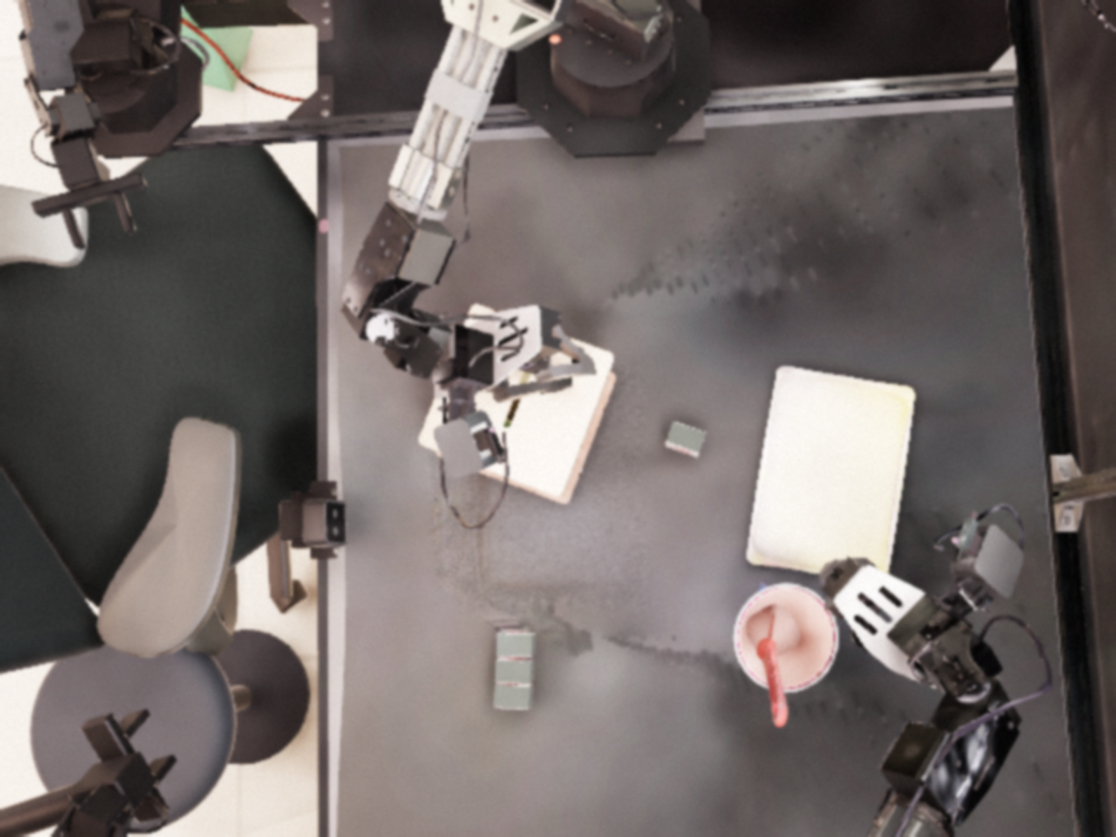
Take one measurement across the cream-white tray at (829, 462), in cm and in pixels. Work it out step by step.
Actual size ≈ 14.2 cm
Opposite edges: (760, 463), (901, 485)
Size in pixels = √((901 - 760)² + (485 - 463)²) = 143 px
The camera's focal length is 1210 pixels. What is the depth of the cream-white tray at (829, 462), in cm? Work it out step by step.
Distance = focal length · actual size / size in pixels = 1210 · 14.2 / 143 = 120.2 cm
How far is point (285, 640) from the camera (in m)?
2.018
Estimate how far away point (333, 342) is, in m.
1.295
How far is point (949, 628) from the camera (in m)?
0.928
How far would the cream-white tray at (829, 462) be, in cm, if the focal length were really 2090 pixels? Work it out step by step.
Distance = focal length · actual size / size in pixels = 2090 · 14.2 / 143 = 207.5 cm
